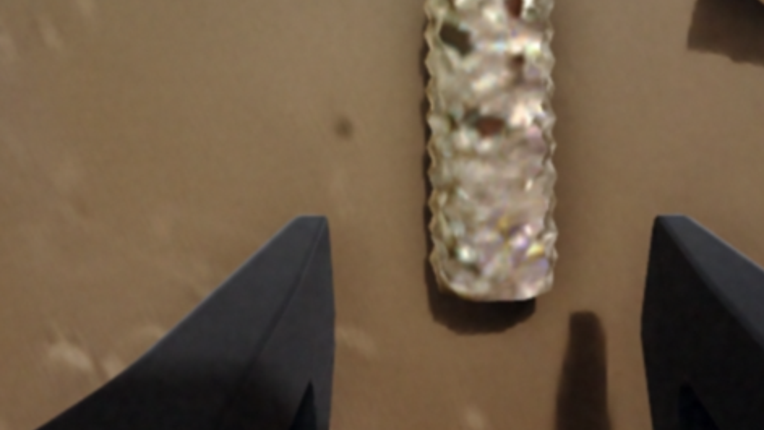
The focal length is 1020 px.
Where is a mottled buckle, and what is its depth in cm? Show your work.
Location: (472, 200)
Endpoints: (430, 137), (551, 136)
Size in the image = √((551 − 430)² + (137 − 136)²) = 121 px
Actual size ≈ 1.3 cm
Depth = focal length × actual size / size in the image = 1020 × 1.3 / 121 = 11.0 cm
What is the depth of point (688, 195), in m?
0.122
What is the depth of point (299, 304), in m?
0.073
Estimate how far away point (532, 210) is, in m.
0.108
